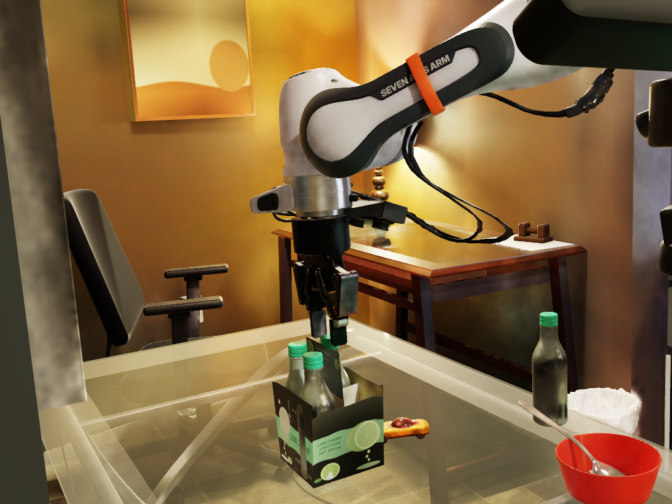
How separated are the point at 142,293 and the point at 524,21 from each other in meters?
2.648

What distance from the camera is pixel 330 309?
3.298ft

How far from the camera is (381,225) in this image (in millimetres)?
1021

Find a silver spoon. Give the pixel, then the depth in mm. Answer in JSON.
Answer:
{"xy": [604, 469], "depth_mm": 930}

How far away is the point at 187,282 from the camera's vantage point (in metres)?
2.922

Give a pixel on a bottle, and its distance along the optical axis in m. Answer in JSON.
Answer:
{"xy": [545, 350], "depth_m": 1.094}

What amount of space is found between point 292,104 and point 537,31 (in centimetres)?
64.5

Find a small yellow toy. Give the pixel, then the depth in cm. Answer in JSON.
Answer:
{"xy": [394, 429], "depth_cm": 108.9}

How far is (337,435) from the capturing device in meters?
0.976

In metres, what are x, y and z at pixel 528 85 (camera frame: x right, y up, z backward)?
(0.214, 0.184, -0.849)

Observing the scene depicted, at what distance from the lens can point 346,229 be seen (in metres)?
1.009

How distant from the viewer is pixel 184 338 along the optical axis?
93.92 inches

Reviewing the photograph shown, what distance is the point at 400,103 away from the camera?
2.722 feet

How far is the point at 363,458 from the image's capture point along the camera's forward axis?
3.293 ft

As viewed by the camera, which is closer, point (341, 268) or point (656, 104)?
point (656, 104)

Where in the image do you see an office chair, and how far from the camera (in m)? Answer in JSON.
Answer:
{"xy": [128, 303], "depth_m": 2.609}

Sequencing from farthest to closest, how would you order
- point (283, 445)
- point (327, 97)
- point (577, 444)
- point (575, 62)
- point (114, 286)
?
point (114, 286)
point (283, 445)
point (577, 444)
point (327, 97)
point (575, 62)

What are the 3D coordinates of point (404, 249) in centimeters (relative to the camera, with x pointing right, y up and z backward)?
(23.6, 1.0, -266.9)

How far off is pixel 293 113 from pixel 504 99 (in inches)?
10.39

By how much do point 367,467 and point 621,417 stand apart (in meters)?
1.463

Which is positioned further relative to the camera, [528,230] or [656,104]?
[528,230]
